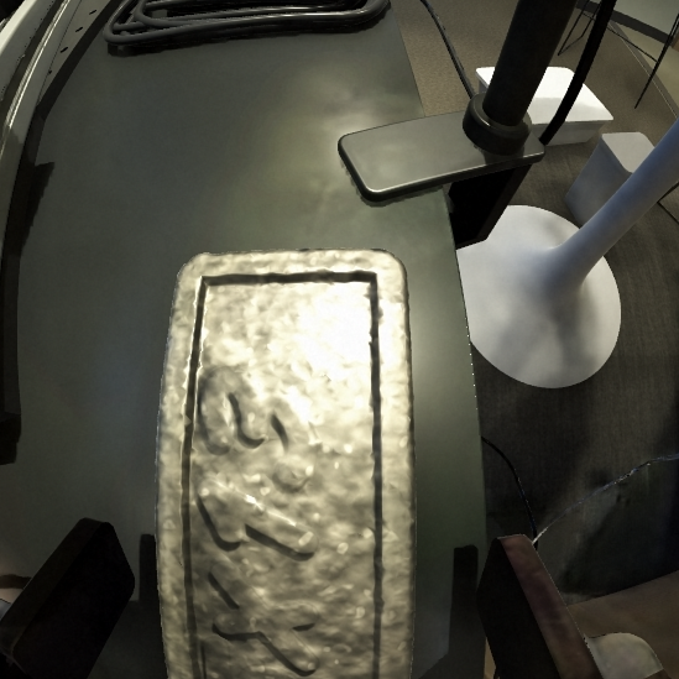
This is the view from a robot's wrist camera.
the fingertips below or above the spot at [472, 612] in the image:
above
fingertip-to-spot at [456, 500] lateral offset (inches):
right: 1.6
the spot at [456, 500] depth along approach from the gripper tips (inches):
0.7
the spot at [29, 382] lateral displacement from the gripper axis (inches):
left: 3.7
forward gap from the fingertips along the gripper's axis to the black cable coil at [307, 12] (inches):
4.3
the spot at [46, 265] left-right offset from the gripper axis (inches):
left: 3.9
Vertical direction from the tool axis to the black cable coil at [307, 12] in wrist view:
up
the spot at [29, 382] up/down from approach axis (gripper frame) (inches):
up: 0.9
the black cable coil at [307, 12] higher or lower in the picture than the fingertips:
higher
